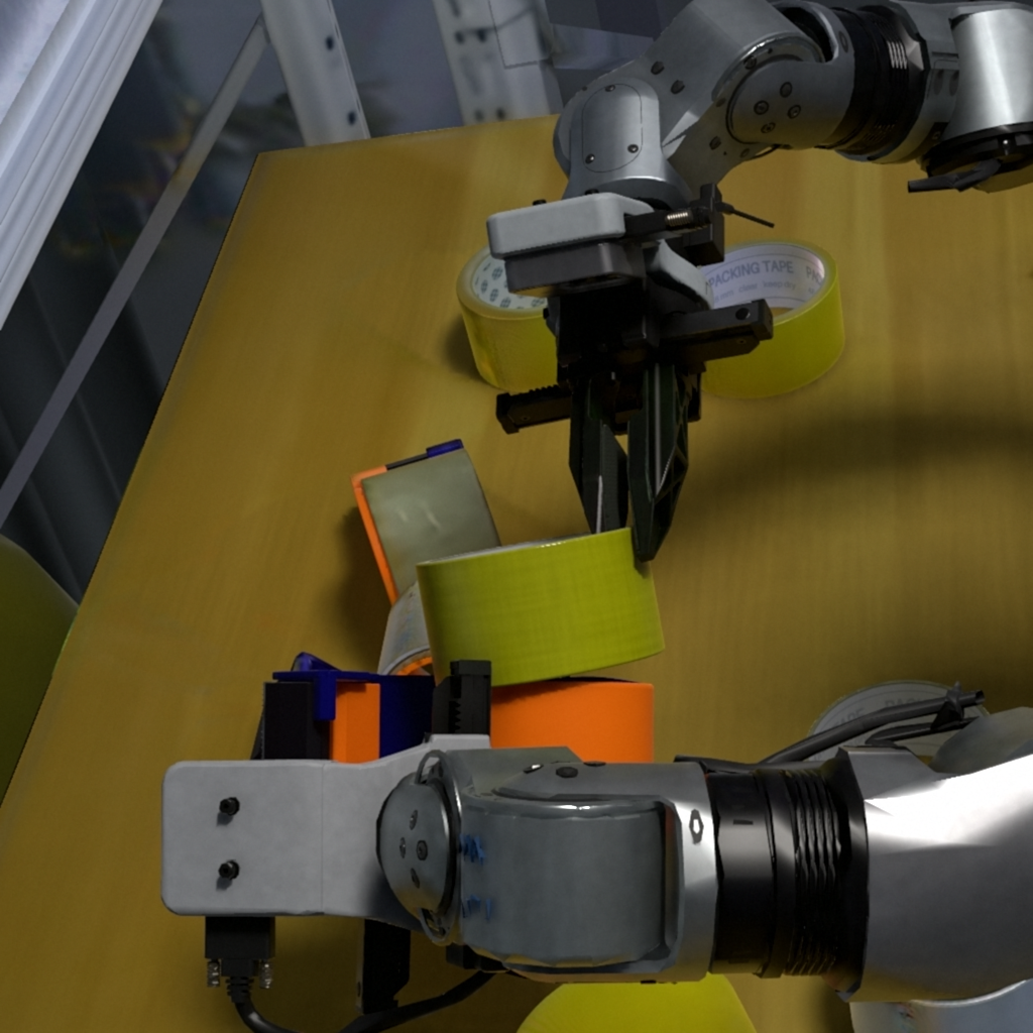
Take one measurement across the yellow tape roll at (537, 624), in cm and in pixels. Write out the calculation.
Physical size ≈ 8.4 cm
Opposite edges: (426, 630), (654, 589)
Size in the image = sqrt((654 - 426)^2 + (630 - 589)^2) = 232 px
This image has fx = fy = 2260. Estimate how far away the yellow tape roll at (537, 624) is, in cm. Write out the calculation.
Distance = focal length * physical size / size in the image = 2260 * 8.4 / 232 = 81.8 cm
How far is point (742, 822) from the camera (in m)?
0.60
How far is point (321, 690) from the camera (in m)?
0.83
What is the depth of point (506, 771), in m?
0.65
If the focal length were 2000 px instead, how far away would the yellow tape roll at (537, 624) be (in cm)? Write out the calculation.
Distance = focal length * physical size / size in the image = 2000 * 8.4 / 232 = 72.4 cm
